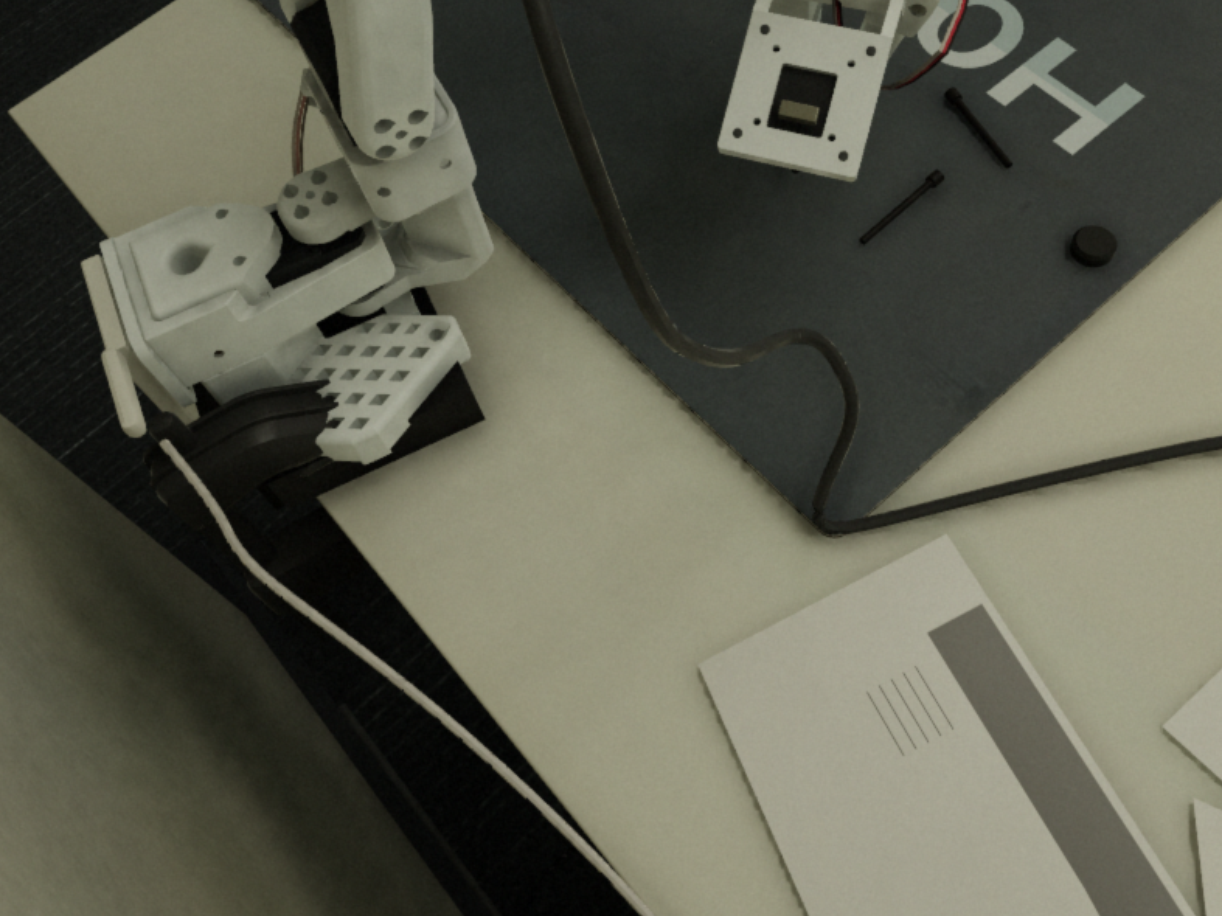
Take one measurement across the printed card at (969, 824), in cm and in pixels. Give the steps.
True span: about 9.8 cm
Opposite edges: (805, 910), (1092, 760)
Span in the image = sqrt((1092 - 805)^2 + (910 - 760)^2) = 324 px
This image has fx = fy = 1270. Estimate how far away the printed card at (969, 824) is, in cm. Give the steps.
Depth = focal length * true span / span in the image = 1270 * 9.8 / 324 = 38.4 cm
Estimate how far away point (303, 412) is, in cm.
43.0
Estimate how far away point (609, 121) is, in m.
0.52
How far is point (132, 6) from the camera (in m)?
1.65
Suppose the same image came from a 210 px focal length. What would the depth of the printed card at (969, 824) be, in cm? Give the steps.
Depth = focal length * true span / span in the image = 210 * 9.8 / 324 = 6.4 cm
